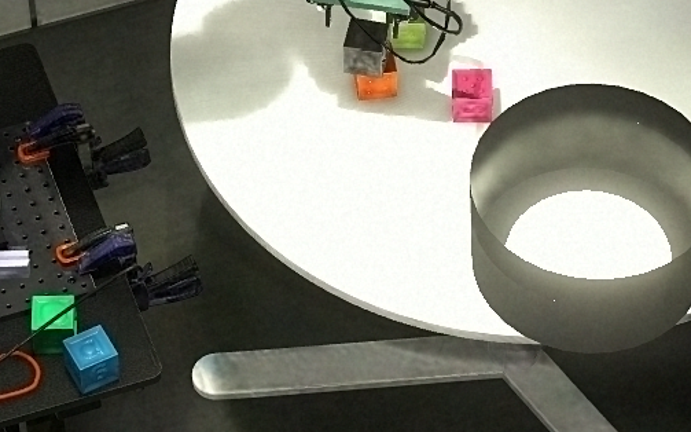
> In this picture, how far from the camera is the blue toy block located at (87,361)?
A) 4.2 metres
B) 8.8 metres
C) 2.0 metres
A
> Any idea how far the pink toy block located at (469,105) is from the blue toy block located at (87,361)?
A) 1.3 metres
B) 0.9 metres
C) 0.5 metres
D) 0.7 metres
D
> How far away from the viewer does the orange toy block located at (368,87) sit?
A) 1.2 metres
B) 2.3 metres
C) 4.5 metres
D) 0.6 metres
C
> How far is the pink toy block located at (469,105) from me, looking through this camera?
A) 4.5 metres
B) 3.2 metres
A
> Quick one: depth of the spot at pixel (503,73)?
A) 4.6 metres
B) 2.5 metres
A
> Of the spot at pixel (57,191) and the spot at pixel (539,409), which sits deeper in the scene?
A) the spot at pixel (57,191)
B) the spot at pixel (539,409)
B
